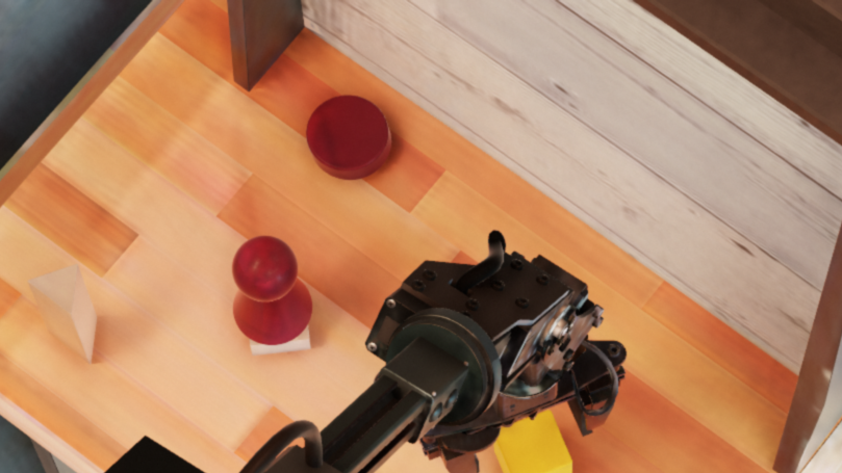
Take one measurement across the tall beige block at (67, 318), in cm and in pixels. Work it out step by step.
Actual size ~ 2.5 cm
Endpoints: (45, 327), (94, 309)
Size in pixels = sqrt((94 - 45)**2 + (327 - 309)**2) = 52 px
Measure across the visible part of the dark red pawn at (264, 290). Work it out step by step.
Actual size ~ 3.5 cm
Endpoints: (237, 291), (307, 289)
Size in pixels = sqrt((307 - 237)**2 + (291 - 289)**2) = 70 px
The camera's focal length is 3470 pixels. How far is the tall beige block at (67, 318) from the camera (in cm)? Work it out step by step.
Distance from the camera = focal length * actual size / size in pixels = 3470 * 2.5 / 52 = 166.8 cm
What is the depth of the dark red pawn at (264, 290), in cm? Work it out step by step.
Distance from the camera = focal length * actual size / size in pixels = 3470 * 3.5 / 70 = 173.5 cm
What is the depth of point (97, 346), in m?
1.695
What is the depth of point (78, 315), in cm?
164.3
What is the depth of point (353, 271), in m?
1.706
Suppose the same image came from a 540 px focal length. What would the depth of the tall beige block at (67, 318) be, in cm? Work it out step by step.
Distance from the camera = focal length * actual size / size in pixels = 540 * 2.5 / 52 = 26.0 cm
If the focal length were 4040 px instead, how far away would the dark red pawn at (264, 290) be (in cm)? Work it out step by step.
Distance from the camera = focal length * actual size / size in pixels = 4040 * 3.5 / 70 = 202.0 cm
